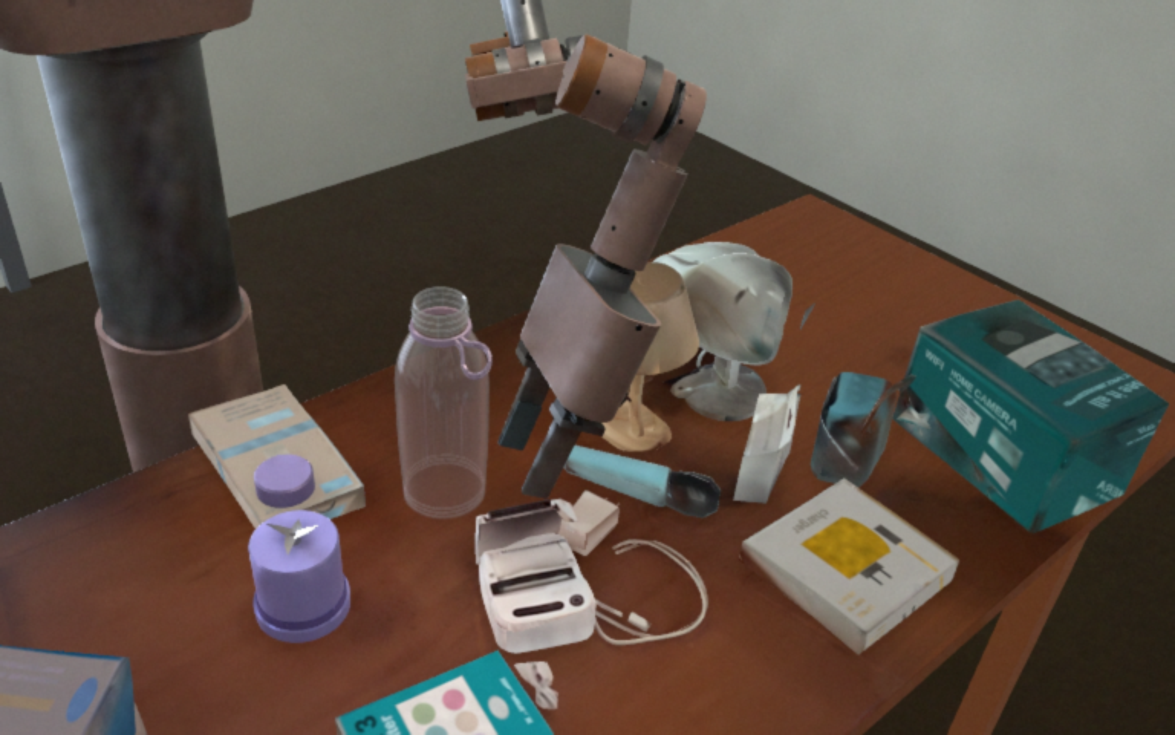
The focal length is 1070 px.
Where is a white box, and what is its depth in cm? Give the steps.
Position in the image: (872, 548)
Edges: (789, 512), (913, 610)
Span in the image = sqrt((913 - 789)^2 + (610 - 512)^2) = 158 px
True span ≈ 13.3 cm
Depth = focal length * true span / span in the image = 1070 * 13.3 / 158 = 90.1 cm
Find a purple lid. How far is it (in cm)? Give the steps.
Position in the image: (292, 475)
Edges: (253, 481), (314, 481)
Span in the image = 314 - 253 = 61 px
True span ≈ 5.1 cm
Depth = focal length * true span / span in the image = 1070 * 5.1 / 61 = 89.5 cm
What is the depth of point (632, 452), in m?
1.04
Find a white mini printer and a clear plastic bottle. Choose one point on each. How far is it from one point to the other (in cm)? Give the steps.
White mini printer: pixel (534, 607), depth ≈ 83.8 cm
Clear plastic bottle: pixel (438, 415), depth ≈ 88.2 cm
Gap across the image ≈ 16.9 cm
Depth gap = 88.2 - 83.8 = 4.4 cm
Total distance = sqrt(gap across the image^2 + depth gap^2) = sqrt(16.9^2 + 4.4^2) = 17.5 cm
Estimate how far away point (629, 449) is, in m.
1.05
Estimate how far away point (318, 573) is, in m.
0.81
